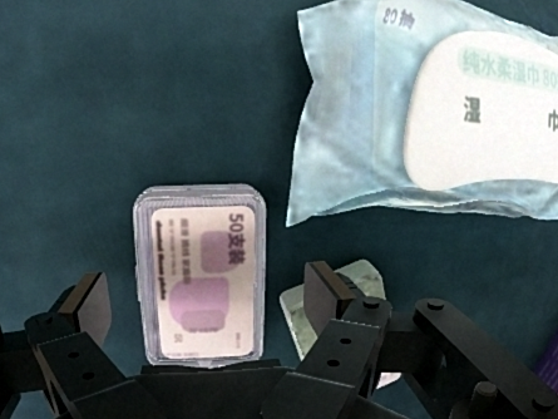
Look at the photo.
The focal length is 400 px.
Operator: Estimate the real-world distance between point column 152, row 210 and the clear floss pick box near column 176, row 256.
Robot: approx. 2.2 cm
Operator: How far does the light blue wet wipes pack near column 406, row 134 lie from the point of view of this shot?
Robot: approx. 14.5 cm
Operator: Say the depth of the clear floss pick box near column 176, row 256.
Robot: approx. 16.5 cm
Operator: how much further back is point column 131, row 230 compared to point column 379, row 153
Robot: approx. 2.9 cm
